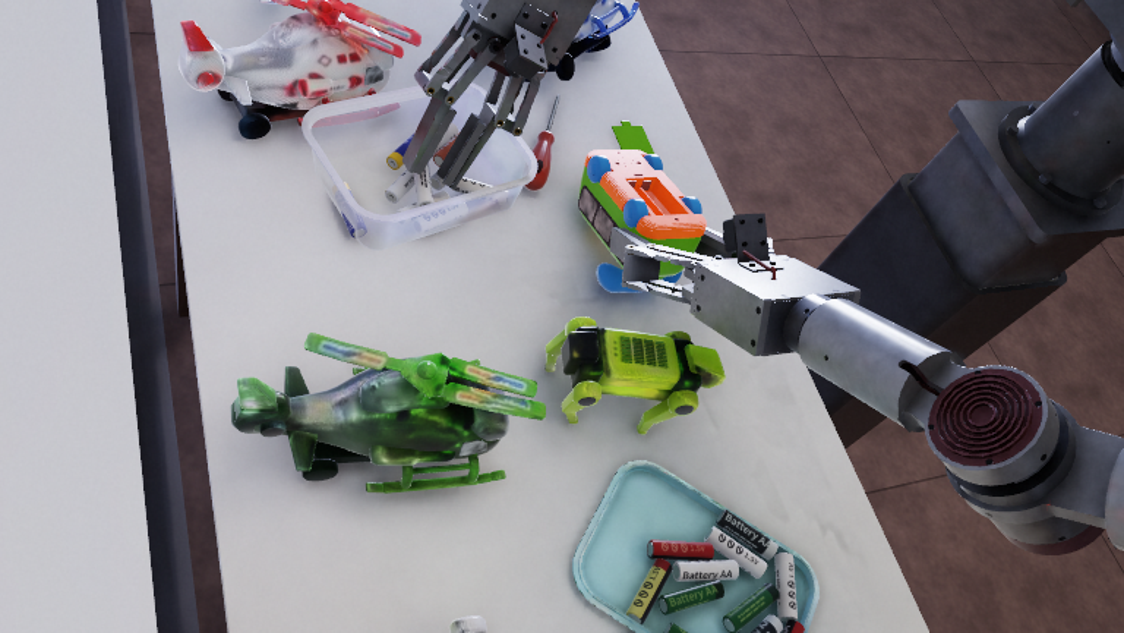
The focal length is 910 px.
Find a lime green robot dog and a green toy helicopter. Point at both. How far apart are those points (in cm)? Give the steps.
Lime green robot dog: pixel (594, 374), depth ≈ 66.6 cm
Green toy helicopter: pixel (457, 408), depth ≈ 60.0 cm
Gap across the image ≈ 9.4 cm
Depth gap = 66.6 - 60.0 = 6.6 cm
Straight-line distance = √(gap across the image² + depth gap²) = √(9.4² + 6.6²) = 11.5 cm
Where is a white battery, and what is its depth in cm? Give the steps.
Location: (789, 611)
Edges: (784, 552), (787, 619)
Span in the image = √((787 - 784)² + (619 - 552)²) = 67 px
Physical span ≈ 5.0 cm
Depth = focal length × physical span / span in the image = 910 × 5.0 / 67 = 67.9 cm
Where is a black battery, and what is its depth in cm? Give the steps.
Location: (767, 548)
Edges: (719, 515), (775, 554)
Span in the image = √((775 - 719)² + (554 - 515)²) = 68 px
Physical span ≈ 5.1 cm
Depth = focal length × physical span / span in the image = 910 × 5.1 / 68 = 68.2 cm
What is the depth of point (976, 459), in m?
0.468
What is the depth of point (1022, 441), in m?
0.457
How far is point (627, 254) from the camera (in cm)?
68.9
